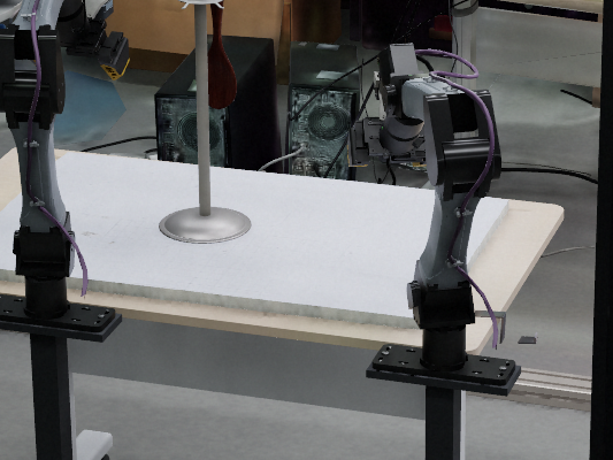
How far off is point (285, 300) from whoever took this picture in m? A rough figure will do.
4.3
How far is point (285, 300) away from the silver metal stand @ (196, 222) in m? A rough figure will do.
0.3
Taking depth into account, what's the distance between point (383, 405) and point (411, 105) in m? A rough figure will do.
0.9
